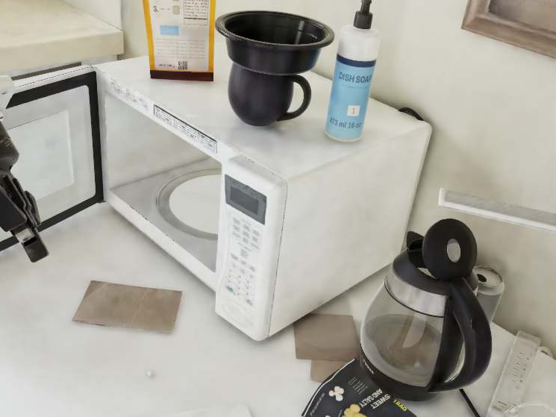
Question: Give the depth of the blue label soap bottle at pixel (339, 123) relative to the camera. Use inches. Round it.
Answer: 38 in, roughly.

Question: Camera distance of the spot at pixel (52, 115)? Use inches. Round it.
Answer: Depth: 43 in.

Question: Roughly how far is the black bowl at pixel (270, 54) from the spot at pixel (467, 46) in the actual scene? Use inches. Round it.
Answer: About 14 in, straight-line.

